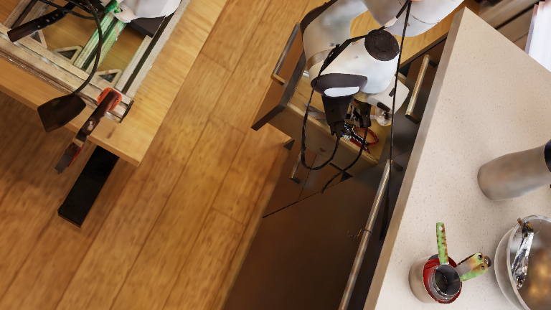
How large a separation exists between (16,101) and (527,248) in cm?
142.0

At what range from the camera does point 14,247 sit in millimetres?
1551

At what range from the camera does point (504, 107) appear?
1213 mm

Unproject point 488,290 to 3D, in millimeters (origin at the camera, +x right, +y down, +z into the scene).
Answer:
(397, 253, 1047)

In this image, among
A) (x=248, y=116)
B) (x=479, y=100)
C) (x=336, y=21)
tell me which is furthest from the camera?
(x=248, y=116)

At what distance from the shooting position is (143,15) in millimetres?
1018

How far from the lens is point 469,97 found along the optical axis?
3.855ft

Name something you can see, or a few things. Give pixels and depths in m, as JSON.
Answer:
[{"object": "metal container", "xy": [531, 172], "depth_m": 1.009}, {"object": "measuring cup", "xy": [444, 271], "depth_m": 0.962}]

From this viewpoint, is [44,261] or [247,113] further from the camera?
[247,113]

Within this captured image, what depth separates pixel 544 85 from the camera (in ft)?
4.25

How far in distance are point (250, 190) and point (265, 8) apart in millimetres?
733

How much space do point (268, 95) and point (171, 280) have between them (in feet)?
2.32

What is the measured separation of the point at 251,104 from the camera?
6.613 ft

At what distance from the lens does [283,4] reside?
2.21 m

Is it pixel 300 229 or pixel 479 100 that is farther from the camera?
pixel 300 229

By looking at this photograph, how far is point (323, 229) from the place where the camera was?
1.32 m

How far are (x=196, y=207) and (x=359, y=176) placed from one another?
0.69 m

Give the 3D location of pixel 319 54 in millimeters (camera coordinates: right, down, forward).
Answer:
(85, -193, 1087)
